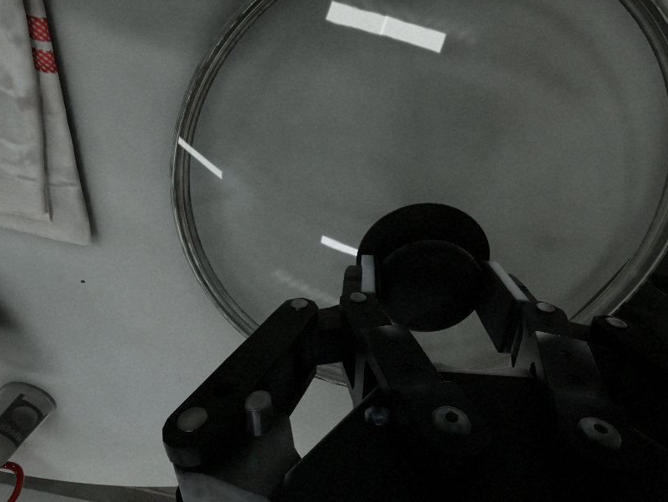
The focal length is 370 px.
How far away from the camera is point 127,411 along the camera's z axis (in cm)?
33.4

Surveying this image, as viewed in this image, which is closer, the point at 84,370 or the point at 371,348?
the point at 371,348

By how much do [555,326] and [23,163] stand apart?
0.256 m

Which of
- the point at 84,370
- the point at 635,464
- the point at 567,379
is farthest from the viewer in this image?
the point at 84,370

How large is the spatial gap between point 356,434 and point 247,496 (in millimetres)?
23

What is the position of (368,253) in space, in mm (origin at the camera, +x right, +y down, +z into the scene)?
(16, 2, 165)

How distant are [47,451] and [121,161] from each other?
1.155ft

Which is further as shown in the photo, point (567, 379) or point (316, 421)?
point (316, 421)

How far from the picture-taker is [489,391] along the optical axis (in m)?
0.084

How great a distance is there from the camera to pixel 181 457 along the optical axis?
0.223ft

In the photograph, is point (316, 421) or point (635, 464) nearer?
point (635, 464)

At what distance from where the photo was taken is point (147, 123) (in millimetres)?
201

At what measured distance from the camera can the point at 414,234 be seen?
6.09 inches

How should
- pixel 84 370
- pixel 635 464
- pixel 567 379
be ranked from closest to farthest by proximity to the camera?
pixel 635 464, pixel 567 379, pixel 84 370

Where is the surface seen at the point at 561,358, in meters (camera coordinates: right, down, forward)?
(0.054, 0.026, 0.085)

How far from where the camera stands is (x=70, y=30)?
181 millimetres

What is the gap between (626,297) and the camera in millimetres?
196

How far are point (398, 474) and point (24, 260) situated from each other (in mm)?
292

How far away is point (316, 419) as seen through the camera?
319 millimetres

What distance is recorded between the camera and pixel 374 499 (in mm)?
60

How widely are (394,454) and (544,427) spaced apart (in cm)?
3.3

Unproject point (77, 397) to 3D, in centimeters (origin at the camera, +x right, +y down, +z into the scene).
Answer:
(-22.5, 13.1, 32.9)

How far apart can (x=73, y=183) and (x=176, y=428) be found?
19.6 cm
